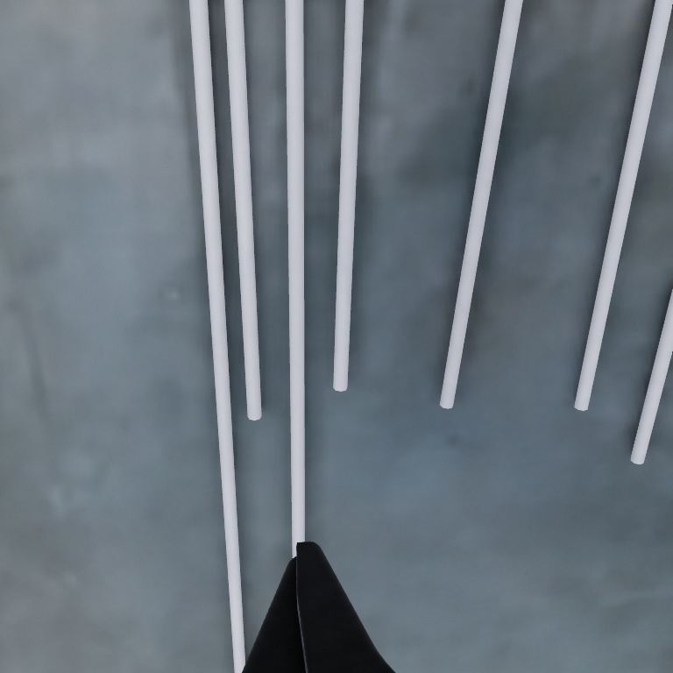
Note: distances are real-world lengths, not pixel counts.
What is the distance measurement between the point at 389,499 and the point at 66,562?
6.5 centimetres

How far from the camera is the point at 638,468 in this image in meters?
0.139

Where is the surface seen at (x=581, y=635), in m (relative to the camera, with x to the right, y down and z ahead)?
(0.055, 0.067, 0.159)

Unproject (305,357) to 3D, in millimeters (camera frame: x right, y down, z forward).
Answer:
(-5, 4, 123)

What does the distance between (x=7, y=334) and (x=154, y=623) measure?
7.0 cm

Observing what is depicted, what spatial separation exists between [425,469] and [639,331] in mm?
46

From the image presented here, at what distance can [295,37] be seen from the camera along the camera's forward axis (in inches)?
3.85

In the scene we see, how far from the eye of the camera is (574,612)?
15.5cm

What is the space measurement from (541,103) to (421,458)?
0.066m

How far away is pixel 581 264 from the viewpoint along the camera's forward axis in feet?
0.389

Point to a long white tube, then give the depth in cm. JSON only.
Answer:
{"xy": [236, 48], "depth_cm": 9.8}

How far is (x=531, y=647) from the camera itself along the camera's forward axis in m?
0.159

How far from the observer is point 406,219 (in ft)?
0.372

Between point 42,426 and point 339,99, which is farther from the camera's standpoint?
point 42,426

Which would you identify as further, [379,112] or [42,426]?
[42,426]

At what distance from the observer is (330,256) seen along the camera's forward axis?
0.379ft

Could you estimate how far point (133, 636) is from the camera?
0.150 m
